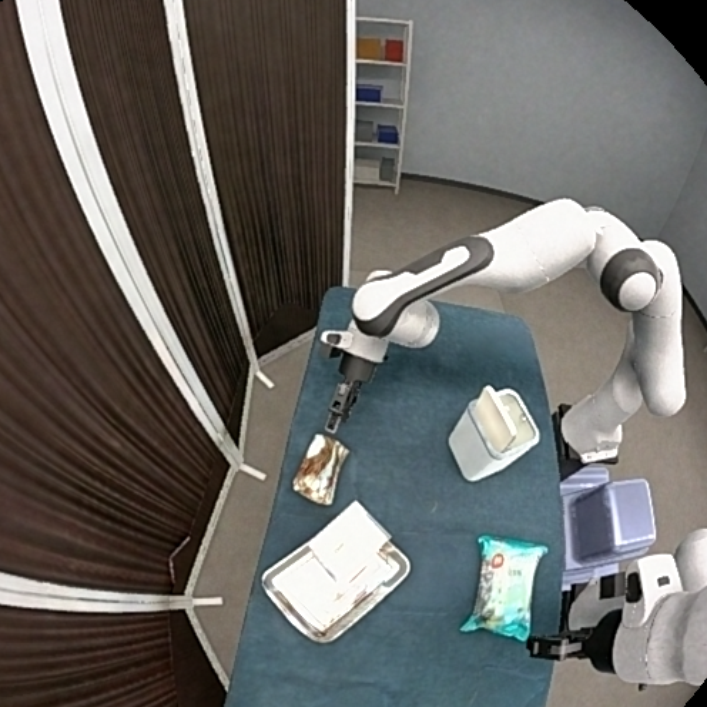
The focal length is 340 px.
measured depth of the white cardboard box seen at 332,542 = 46.6cm.
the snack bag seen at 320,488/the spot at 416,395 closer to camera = The snack bag seen at 320,488.
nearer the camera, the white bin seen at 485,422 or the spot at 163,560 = The white bin seen at 485,422.
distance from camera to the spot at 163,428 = 79.6cm.
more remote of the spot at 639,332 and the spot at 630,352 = The spot at 630,352.
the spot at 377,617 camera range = 53.1cm.
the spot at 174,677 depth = 54.6cm.
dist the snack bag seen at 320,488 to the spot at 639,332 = 73.2cm.
